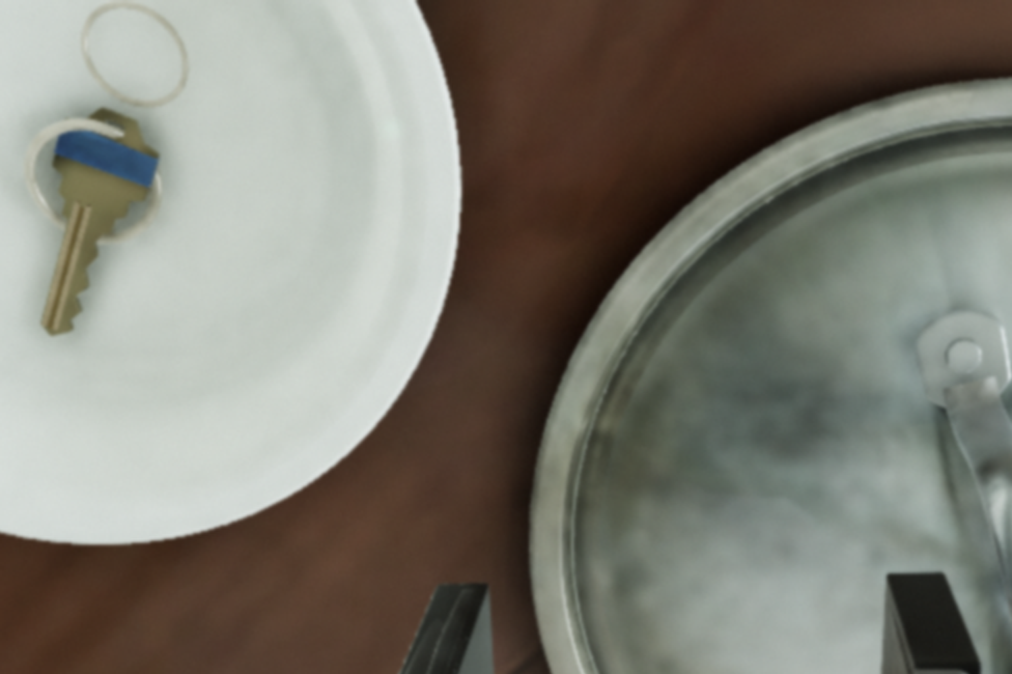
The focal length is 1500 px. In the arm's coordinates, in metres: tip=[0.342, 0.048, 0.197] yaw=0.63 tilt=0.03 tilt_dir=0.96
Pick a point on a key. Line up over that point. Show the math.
Key: at (91, 159)
Where the gripper would land: (684, 407)
Offset right in the picture ≈ -0.110 m
Offset up in the picture ≈ 0.049 m
Picture right, in the arm's axes = (cos(yaw), sin(yaw)) = (cos(0.63), sin(0.63)) = (0.808, 0.589)
Picture up, in the arm's axes = (-sin(yaw), cos(yaw)) = (-0.589, 0.808)
Move = offset right × picture right + offset up × picture up = -0.110 × (0.808, 0.589) + 0.049 × (-0.589, 0.808) = (-0.118, -0.025) m
Target = tip + move = (0.342, 0.048) + (-0.118, -0.025) = (0.224, 0.023) m
Distance to move = √((-0.118)² + (-0.025)²) = 0.121 m
Lined up before moving (within 0.02 m)? 0.121 ≥ 0.02, so no
